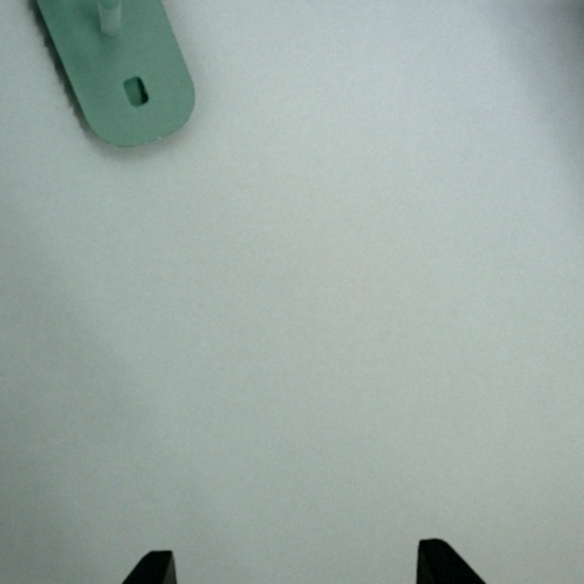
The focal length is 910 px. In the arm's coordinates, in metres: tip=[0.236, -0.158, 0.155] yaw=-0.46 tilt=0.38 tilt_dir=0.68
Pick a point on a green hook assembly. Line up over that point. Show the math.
Green hook assembly: at (94, 43)
Going straight down, the gripper lands at: (215, 389)
Gap right in the picture ≈ -0.021 m
Gap up in the picture ≈ 0.074 m
Picture right, in the arm's axes = (cos(yaw), sin(yaw)) = (cos(-0.46), sin(-0.46)) = (0.896, -0.444)
Picture up, in the arm's axes = (-sin(yaw), cos(yaw)) = (0.444, 0.896)
Move = gap right * picture right + gap up * picture up = -0.021 * (0.896, -0.444) + 0.074 * (0.444, 0.896) = (0.014, 0.076) m
Goal = tip + move = (0.236, -0.158) + (0.014, 0.076) = (0.250, -0.082) m
Length of the move = sqrt(0.014^2 + 0.076^2) = 0.077 m
Lined up before the move (within 0.02 m)? 0.077 >= 0.02, so no
